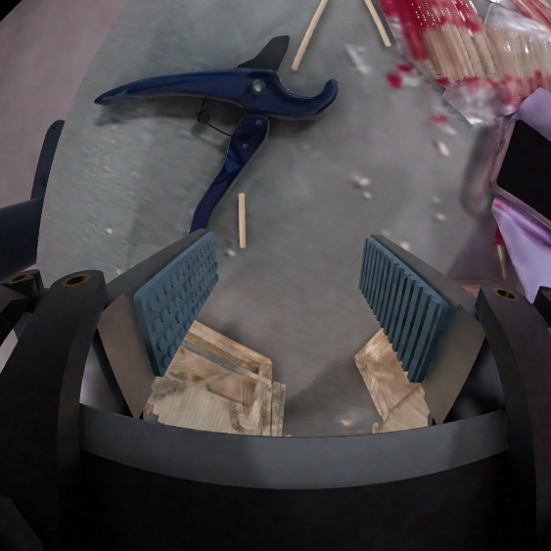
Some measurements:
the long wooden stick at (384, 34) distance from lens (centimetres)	14.4
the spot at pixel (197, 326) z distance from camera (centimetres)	24.4
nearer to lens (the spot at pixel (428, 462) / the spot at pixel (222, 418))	spot at pixel (428, 462)
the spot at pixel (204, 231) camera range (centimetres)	9.9
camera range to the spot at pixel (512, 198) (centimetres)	17.5
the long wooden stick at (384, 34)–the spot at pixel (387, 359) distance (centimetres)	30.7
